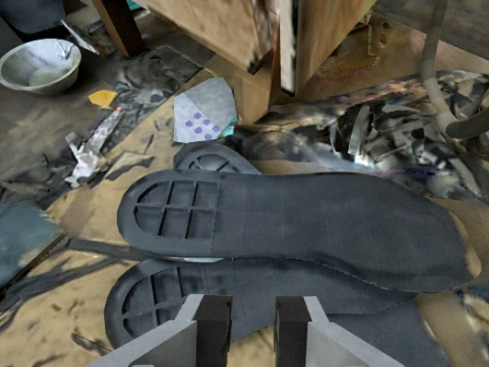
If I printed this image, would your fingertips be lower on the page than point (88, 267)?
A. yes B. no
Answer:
A
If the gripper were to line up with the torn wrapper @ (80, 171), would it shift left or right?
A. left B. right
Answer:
A
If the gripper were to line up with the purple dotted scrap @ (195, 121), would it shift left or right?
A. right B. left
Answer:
B
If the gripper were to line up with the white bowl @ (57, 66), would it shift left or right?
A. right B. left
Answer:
B
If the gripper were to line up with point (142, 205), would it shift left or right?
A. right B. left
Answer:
B
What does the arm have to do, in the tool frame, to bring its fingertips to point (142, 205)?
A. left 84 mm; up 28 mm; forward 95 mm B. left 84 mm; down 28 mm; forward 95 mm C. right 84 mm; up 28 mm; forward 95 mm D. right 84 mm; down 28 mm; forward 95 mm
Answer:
A
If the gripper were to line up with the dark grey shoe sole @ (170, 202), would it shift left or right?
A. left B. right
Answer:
A
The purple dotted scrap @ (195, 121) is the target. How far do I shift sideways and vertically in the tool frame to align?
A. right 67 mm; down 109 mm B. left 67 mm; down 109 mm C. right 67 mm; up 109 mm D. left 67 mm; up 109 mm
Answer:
D
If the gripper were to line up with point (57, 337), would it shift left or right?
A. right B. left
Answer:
B
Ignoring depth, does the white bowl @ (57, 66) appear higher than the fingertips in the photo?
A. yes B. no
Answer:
A
